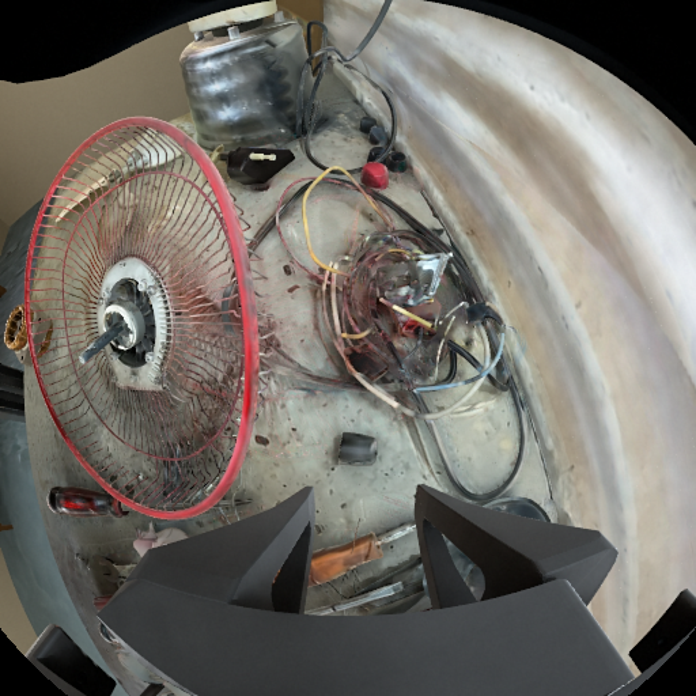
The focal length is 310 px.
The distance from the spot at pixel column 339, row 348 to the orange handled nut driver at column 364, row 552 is 15 centimeters.
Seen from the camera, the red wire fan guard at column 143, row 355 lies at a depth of 21 centimeters.
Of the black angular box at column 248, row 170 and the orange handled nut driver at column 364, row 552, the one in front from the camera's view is the orange handled nut driver.
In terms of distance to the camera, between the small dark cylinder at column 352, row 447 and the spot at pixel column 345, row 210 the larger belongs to the spot at pixel column 345, row 210.
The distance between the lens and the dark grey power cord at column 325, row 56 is 23 centimeters.
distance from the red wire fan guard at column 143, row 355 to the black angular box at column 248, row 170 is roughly 20 centimeters
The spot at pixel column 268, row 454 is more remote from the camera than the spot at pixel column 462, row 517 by 16 centimeters.
